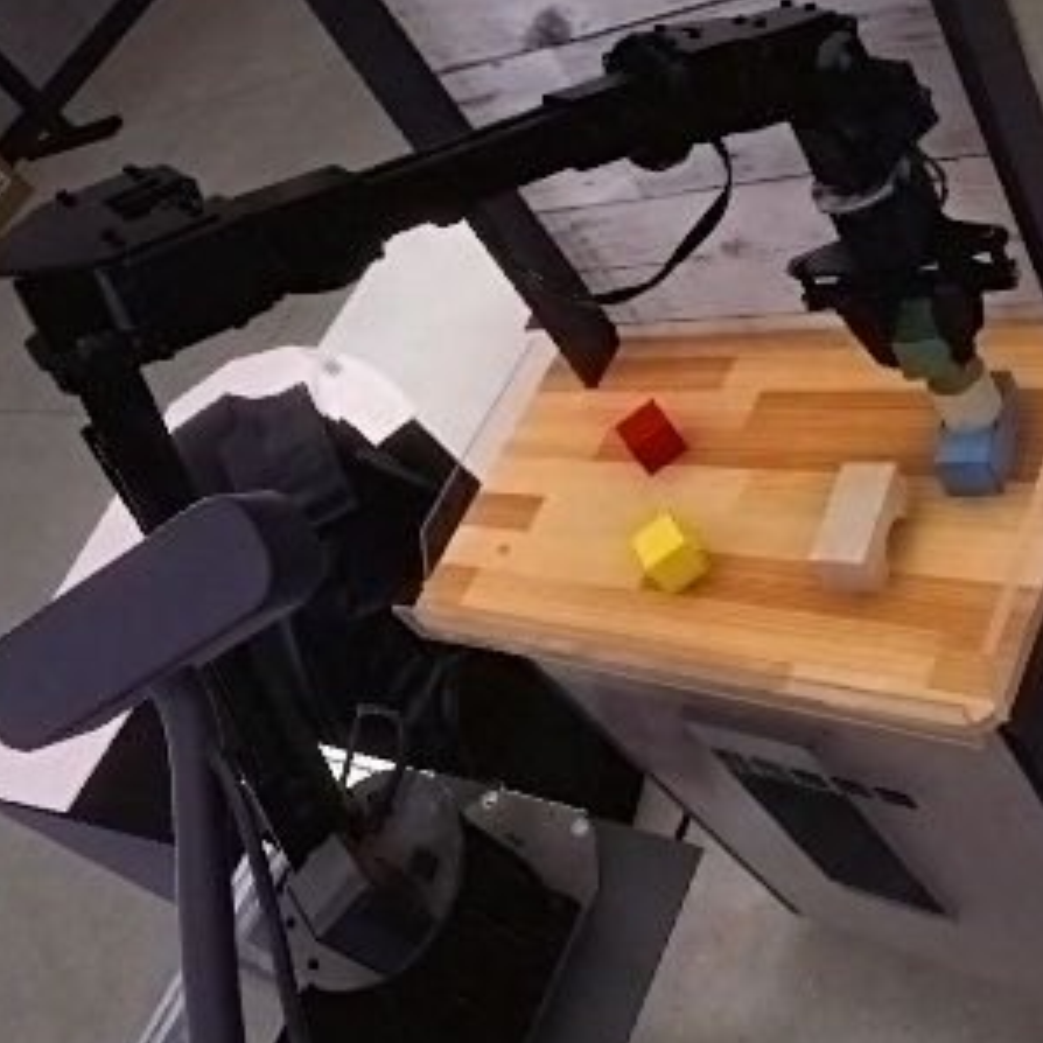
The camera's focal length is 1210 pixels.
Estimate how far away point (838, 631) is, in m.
0.617
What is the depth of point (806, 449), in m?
0.703
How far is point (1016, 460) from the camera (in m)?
0.618
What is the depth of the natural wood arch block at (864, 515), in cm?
62.7
